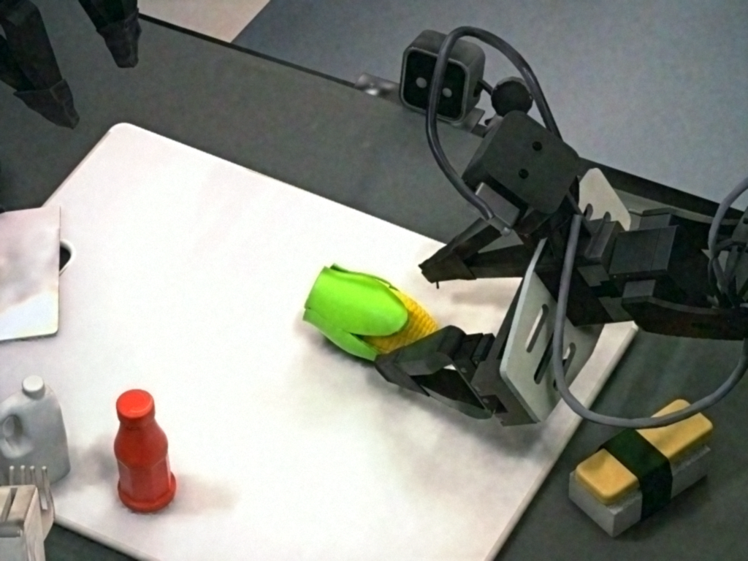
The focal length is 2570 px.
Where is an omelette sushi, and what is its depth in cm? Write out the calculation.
Pixel: (657, 464)
Opposite edges: (582, 510), (711, 422)
Apparent size = sqrt((711 - 582)^2 + (510 - 422)^2) = 156 px
Actual size: about 8.4 cm
Distance = focal length * actual size / apparent size = 2570 * 8.4 / 156 = 138.4 cm
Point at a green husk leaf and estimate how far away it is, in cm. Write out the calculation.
Pixel: (352, 314)
Opposite edges: (314, 282), (404, 327)
Apparent size = sqrt((404 - 314)^2 + (327 - 282)^2) = 101 px
Actual size: about 5.6 cm
Distance = focal length * actual size / apparent size = 2570 * 5.6 / 101 = 142.5 cm
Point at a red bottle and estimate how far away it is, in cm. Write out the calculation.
Pixel: (141, 466)
Opposite edges: (114, 453), (167, 448)
Apparent size = sqrt((167 - 114)^2 + (453 - 448)^2) = 53 px
Actual size: about 2.8 cm
Distance = focal length * actual size / apparent size = 2570 * 2.8 / 53 = 135.8 cm
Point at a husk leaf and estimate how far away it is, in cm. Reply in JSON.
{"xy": [345, 337], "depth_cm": 142.7}
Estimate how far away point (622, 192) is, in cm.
154.4
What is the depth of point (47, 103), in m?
1.364
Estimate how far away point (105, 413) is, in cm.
142.7
